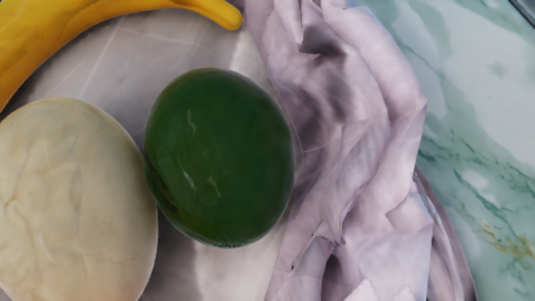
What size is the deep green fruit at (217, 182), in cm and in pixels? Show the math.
Physical size ≈ 6.5 cm
Edge pixels: (213, 247), (225, 69)
Size in the image = √((225 − 213)² + (247 − 69)²) = 178 px
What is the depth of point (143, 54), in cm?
20.8
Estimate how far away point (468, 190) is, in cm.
18.9
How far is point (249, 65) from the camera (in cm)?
20.8
